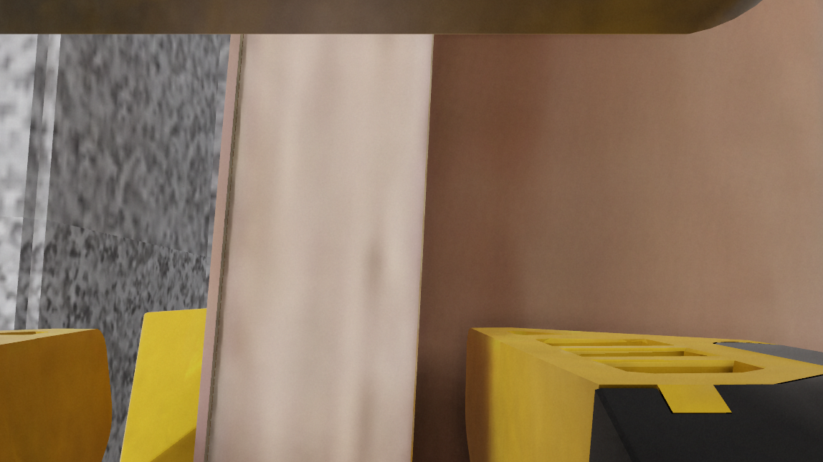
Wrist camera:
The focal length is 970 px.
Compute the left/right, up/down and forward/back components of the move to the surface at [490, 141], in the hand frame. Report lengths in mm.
right: 29mm, up: 21mm and forward: 34mm
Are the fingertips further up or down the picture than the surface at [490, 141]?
down
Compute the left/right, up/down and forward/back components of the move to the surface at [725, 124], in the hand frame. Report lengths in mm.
right: 65mm, up: 24mm and forward: 35mm
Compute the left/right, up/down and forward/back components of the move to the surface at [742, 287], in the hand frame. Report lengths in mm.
right: 66mm, up: 2mm and forward: 23mm
